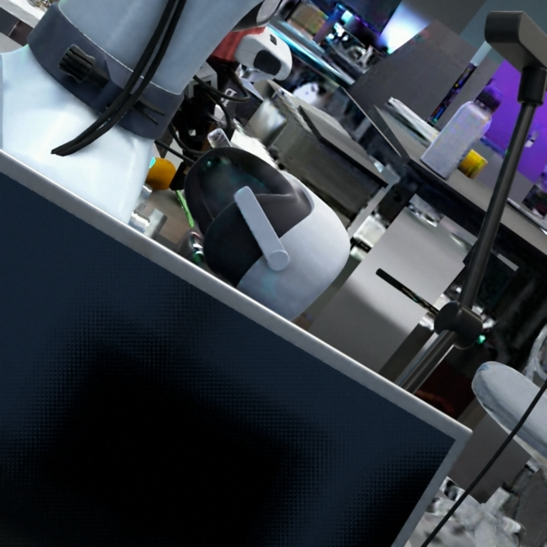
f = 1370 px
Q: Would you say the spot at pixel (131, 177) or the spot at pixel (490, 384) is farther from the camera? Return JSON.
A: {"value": "spot at pixel (490, 384)"}
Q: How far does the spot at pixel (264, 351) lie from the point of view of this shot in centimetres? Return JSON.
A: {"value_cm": 62.0}
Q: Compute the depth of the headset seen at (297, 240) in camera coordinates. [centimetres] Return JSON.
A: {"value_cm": 114.5}
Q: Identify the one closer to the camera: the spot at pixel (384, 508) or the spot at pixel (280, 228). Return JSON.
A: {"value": "spot at pixel (384, 508)"}
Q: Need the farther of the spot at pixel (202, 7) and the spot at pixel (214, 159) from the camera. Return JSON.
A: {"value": "spot at pixel (214, 159)"}
